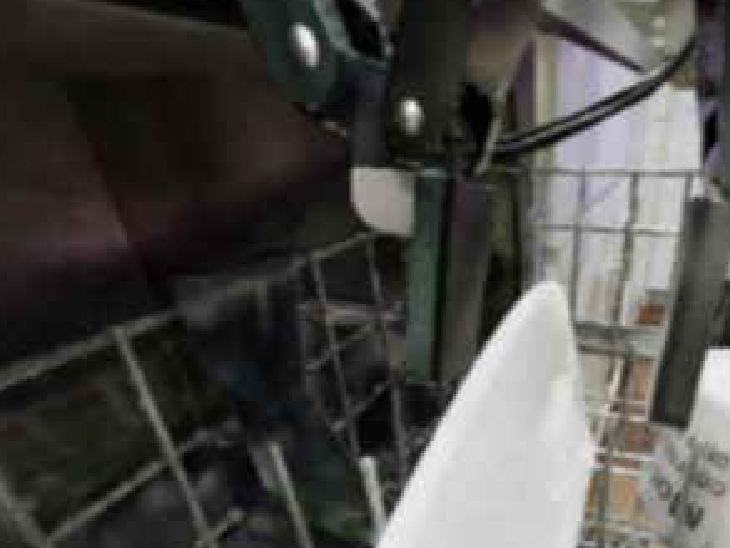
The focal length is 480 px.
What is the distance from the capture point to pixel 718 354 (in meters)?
0.229

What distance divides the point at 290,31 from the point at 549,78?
0.404 metres

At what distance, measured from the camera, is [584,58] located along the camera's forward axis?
521 millimetres

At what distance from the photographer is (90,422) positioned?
2.333ft

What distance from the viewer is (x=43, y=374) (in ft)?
2.227

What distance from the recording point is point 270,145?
597mm

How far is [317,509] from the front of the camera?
0.850 ft

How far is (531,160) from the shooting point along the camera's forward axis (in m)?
0.454

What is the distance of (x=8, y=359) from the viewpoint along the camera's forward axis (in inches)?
25.80

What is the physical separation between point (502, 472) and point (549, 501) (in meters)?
0.016

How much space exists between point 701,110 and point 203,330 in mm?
209

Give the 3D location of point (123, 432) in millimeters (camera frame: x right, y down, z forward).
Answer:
(-302, 235, 741)

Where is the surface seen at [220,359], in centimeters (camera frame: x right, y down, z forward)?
(-5.9, 4.6, 24.7)

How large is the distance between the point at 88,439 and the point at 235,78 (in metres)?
0.472

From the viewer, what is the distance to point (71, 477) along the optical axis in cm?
68.5

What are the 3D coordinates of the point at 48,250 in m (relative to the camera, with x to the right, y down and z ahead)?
(-0.326, 0.002, 0.701)
